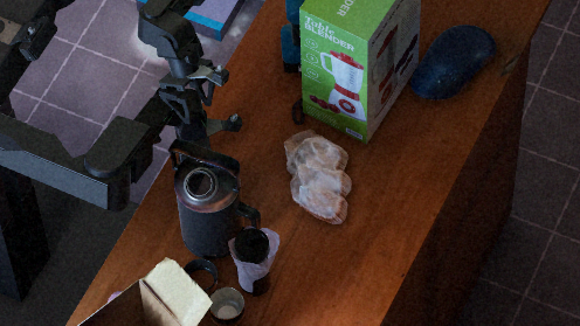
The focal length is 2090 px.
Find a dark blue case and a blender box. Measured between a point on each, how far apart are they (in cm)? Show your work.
Dark blue case: at (473, 47), depth ≈ 462.2 cm
Blender box: at (365, 25), depth ≈ 423.1 cm
Gap in the image plane ≈ 27.6 cm
Depth gap = 462.2 - 423.1 = 39.1 cm
Distance = √(gap in the image plane² + depth gap²) = √(27.6² + 39.1²) = 47.9 cm
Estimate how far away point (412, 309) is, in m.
4.71
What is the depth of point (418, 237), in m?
4.37
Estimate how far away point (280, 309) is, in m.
4.28
